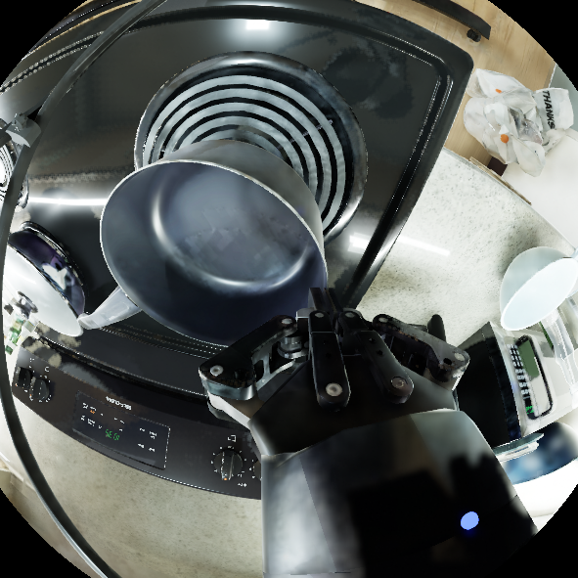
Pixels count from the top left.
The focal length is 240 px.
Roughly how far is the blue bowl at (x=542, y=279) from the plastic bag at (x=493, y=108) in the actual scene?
64.8 centimetres
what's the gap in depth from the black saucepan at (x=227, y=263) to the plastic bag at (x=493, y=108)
16.4 centimetres
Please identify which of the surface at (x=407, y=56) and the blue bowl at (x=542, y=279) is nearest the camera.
the surface at (x=407, y=56)
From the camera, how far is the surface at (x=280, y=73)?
13.9 centimetres
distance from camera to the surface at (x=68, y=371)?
35.8 centimetres
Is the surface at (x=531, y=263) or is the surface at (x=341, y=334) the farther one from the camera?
the surface at (x=531, y=263)
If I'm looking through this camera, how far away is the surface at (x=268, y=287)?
28.3 centimetres
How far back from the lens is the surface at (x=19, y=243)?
20.0 centimetres
